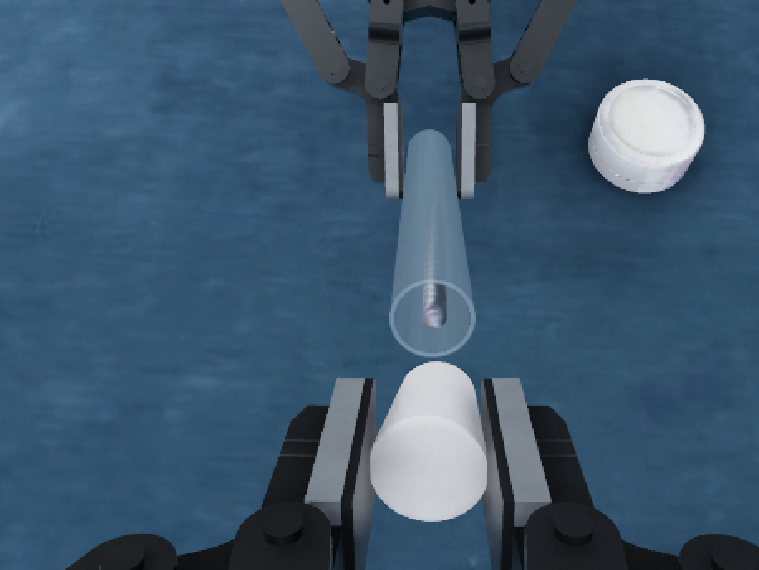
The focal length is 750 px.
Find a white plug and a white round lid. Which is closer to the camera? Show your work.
White plug: pixel (413, 446), depth ≈ 12.7 cm
White round lid: pixel (627, 146), depth ≈ 40.8 cm
Comparison: 12.7 < 40.8
Closer: white plug
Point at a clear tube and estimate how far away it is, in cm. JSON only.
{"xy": [433, 262], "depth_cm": 19.2}
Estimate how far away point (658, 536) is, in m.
0.35
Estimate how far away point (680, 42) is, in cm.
48.0
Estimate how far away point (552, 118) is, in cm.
45.4
